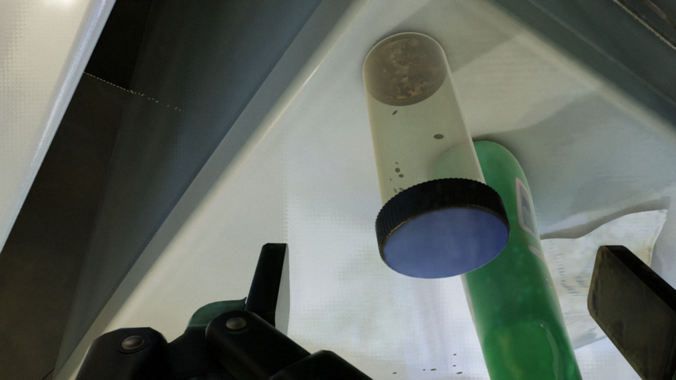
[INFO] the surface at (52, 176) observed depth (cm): 116.4
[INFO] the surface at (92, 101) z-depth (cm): 134.3
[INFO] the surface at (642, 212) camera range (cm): 37.5
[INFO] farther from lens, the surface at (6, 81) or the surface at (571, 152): surface at (571, 152)
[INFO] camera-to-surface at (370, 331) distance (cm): 50.1
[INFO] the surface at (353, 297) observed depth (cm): 45.2
